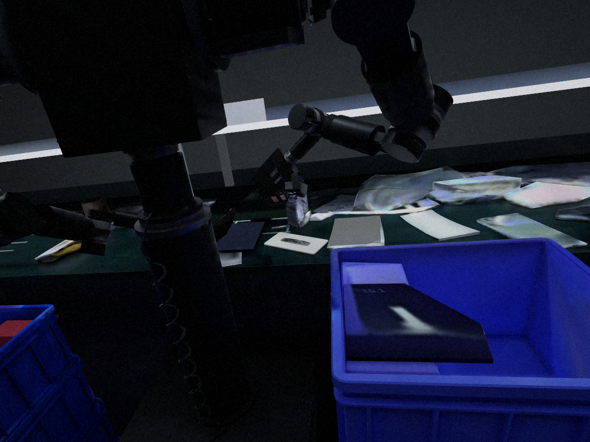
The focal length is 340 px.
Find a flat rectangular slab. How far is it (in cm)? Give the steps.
Location: (350, 234)
Edges: (332, 231), (380, 229)
Apparent size = √((380 − 332)² + (231 − 229)²) = 48 px
Actual size ≈ 15.6 cm
Distance = focal length × actual size / apparent size = 340 × 15.6 / 48 = 110.5 cm
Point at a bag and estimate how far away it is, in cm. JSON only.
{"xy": [436, 196], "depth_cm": 129.5}
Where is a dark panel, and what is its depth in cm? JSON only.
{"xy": [389, 315], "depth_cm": 54.6}
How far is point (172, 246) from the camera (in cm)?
74.4
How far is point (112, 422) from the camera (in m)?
1.512
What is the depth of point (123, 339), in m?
2.025
